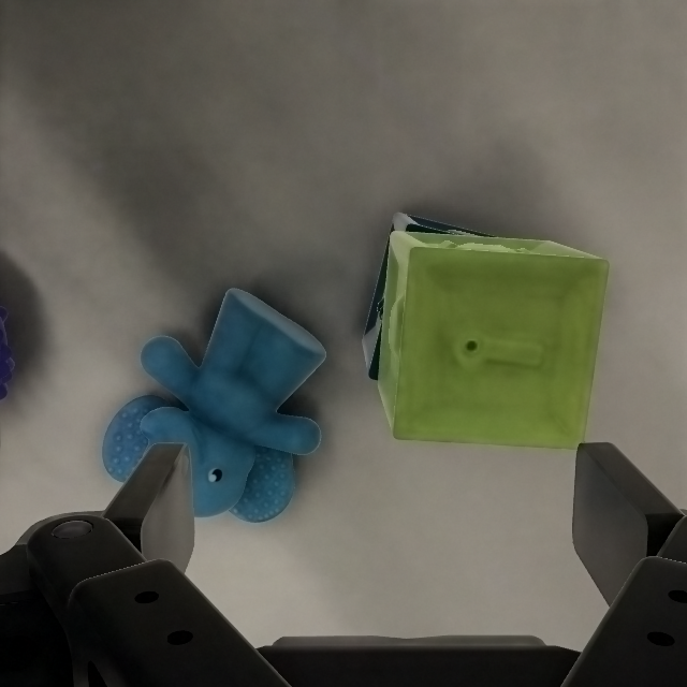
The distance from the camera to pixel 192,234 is 0.319 meters.
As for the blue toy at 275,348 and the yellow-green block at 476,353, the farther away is the blue toy.
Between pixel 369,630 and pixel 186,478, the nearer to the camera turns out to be pixel 186,478.
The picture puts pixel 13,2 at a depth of 0.299 meters.
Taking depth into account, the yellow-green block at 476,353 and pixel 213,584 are 0.188 meters apart.
